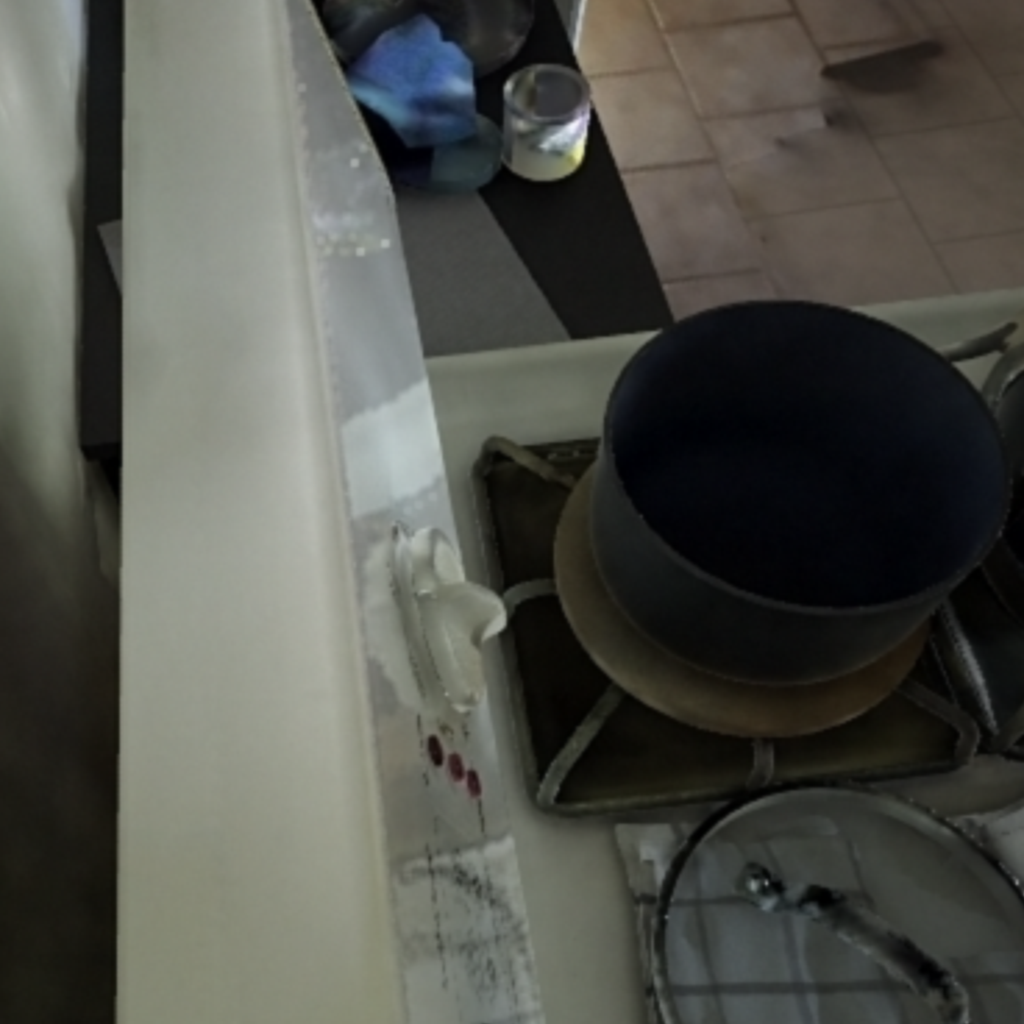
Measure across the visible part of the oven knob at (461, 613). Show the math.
Real span ≈ 5.1 cm
Endpoints: (433, 529), (484, 681)
Span in the image = √((484 − 433)² + (681 − 529)²) = 160 px
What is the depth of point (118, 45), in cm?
109.6
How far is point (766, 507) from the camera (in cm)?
51.8
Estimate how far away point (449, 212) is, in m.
0.940
